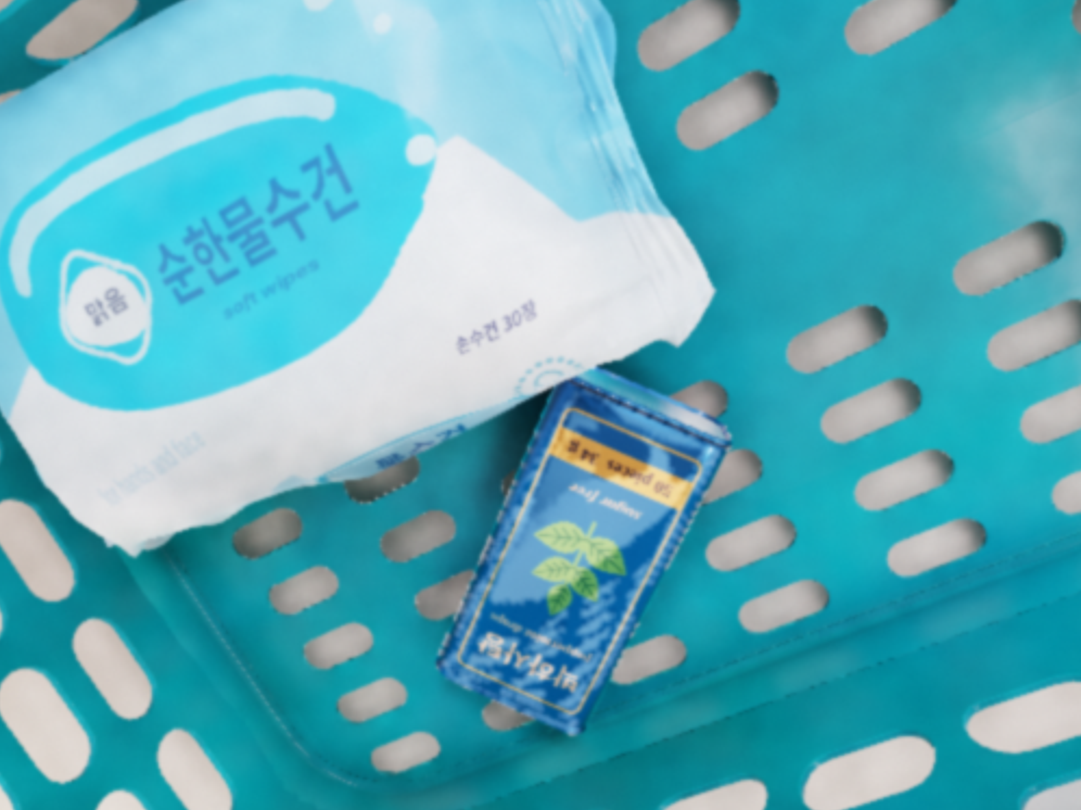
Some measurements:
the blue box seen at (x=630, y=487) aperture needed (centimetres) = 3.7
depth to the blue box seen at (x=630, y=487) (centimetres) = 14.4
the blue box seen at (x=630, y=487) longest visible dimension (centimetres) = 8.0
